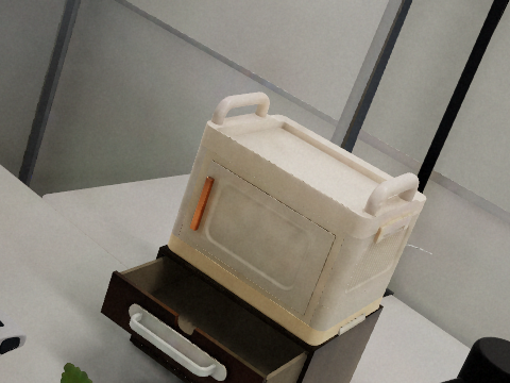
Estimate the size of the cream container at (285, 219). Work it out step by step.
Real span ≈ 40.2 cm
Edge pixels: (192, 168), (391, 275)
Apparent span = √((391 − 192)² + (275 − 168)²) = 226 px
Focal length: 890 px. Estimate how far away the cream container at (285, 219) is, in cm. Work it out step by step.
Depth = focal length × real span / apparent span = 890 × 40.2 / 226 = 158.3 cm
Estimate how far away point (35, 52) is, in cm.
269.7
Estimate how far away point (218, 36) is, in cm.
244.7
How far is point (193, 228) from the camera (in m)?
1.535
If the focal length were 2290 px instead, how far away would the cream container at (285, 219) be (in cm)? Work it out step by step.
Depth = focal length × real span / apparent span = 2290 × 40.2 / 226 = 407.3 cm
